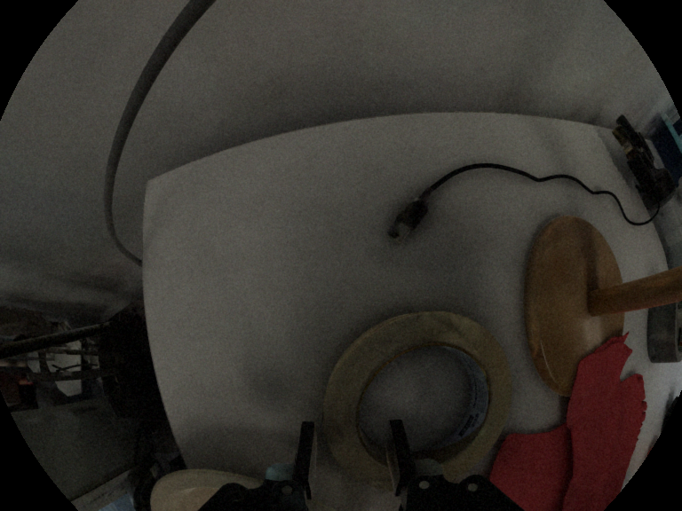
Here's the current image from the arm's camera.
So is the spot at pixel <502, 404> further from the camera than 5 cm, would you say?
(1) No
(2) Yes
(2)
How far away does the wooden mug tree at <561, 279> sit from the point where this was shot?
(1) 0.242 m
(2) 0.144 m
(2)
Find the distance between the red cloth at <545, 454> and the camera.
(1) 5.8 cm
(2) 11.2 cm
(2)
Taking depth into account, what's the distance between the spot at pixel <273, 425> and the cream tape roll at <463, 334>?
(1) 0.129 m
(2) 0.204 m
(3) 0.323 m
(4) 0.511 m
(1)
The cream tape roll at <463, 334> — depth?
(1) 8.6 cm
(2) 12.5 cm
(2)
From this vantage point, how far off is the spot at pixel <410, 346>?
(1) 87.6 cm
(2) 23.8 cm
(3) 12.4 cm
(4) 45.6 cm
(3)
